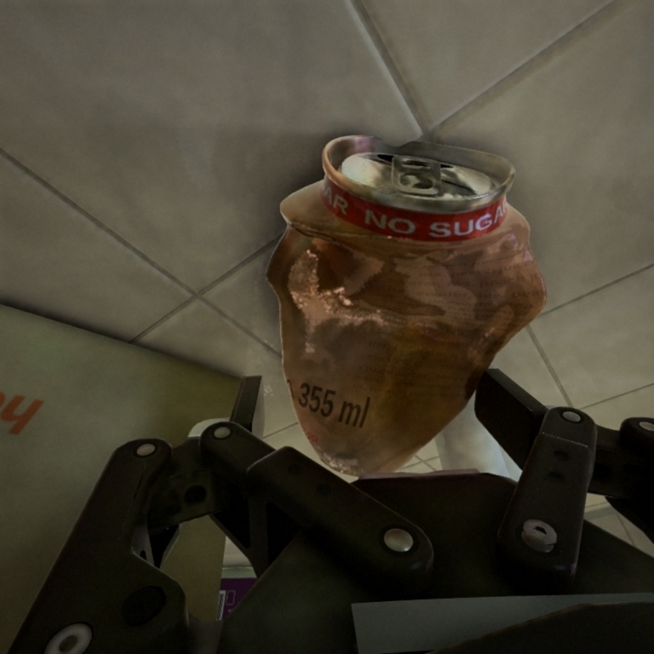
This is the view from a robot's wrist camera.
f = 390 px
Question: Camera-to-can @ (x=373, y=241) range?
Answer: Approximately 10 cm

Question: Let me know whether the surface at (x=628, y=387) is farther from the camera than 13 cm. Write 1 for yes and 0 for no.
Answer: 1

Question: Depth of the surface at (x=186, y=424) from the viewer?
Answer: Approximately 18 cm

